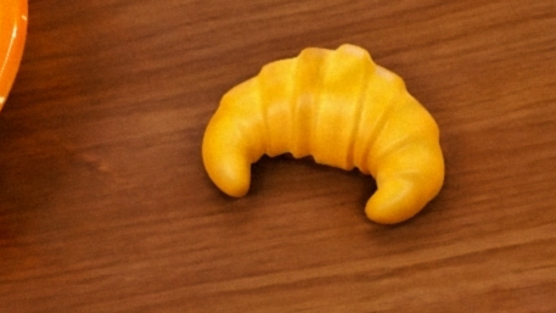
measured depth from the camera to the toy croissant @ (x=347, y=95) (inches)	14.5
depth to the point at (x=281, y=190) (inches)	15.0
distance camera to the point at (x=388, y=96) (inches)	14.6
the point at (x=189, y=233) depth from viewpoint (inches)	14.7
